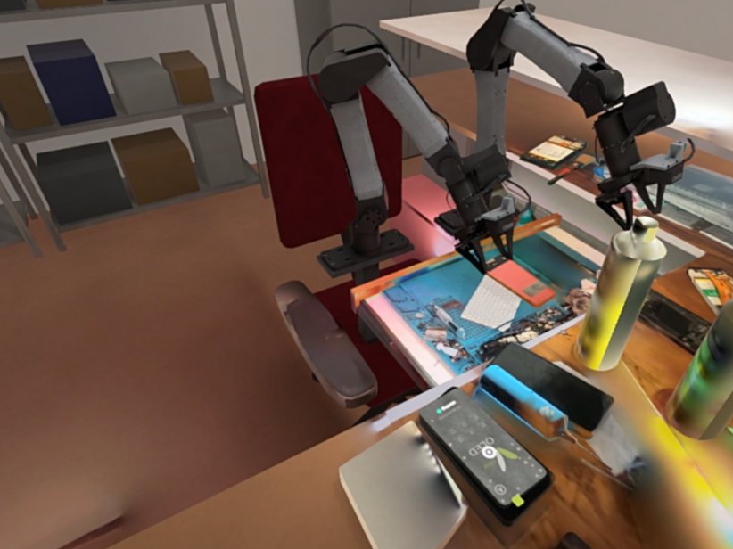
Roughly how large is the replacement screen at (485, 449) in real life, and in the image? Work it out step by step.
True size ≈ 16.1 cm
Opposite edges: (436, 399), (526, 490)
Apparent size = √((526 − 436)² + (490 − 399)²) = 128 px
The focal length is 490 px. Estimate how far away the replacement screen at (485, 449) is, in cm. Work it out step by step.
Depth = focal length × true size / apparent size = 490 × 16.1 / 128 = 61.6 cm
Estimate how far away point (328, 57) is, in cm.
86.0
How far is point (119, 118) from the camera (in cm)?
214.9
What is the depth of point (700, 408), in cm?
60.4
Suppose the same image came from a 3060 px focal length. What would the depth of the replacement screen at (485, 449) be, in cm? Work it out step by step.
Depth = focal length × true size / apparent size = 3060 × 16.1 / 128 = 384.9 cm
